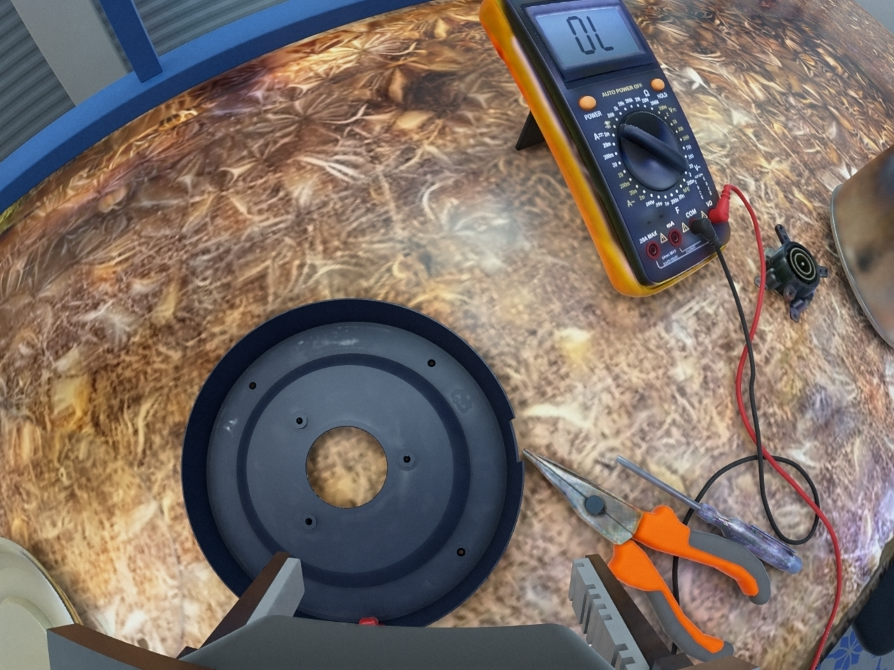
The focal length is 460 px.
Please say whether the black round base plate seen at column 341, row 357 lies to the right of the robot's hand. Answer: no
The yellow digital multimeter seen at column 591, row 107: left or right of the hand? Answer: right
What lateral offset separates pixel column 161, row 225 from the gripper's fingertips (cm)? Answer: 18 cm to the left
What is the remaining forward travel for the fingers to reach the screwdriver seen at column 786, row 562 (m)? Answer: 0.07 m
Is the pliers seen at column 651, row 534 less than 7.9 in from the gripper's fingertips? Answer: yes
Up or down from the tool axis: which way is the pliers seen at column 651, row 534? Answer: down
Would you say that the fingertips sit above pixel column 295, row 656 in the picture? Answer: yes
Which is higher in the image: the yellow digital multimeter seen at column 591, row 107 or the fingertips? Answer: the yellow digital multimeter seen at column 591, row 107
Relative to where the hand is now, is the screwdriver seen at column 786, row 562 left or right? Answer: right
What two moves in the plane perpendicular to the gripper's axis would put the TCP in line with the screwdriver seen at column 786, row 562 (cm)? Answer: 18 cm to the right, 6 cm down
